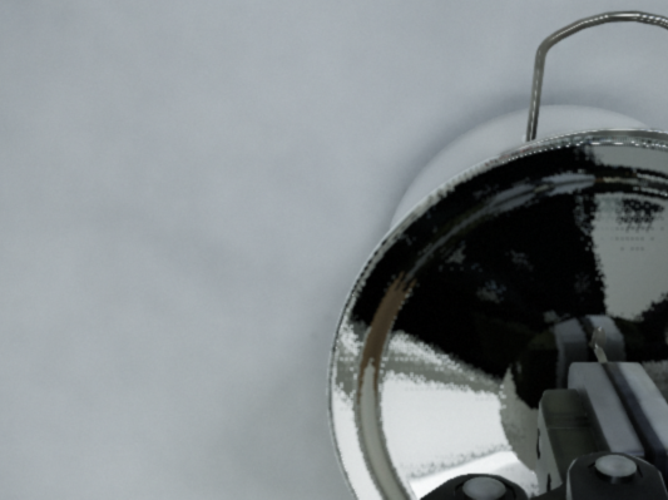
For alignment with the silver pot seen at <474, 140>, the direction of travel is left.
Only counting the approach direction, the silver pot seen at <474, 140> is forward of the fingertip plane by 0.053 metres.
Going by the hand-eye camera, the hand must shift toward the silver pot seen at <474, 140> up.
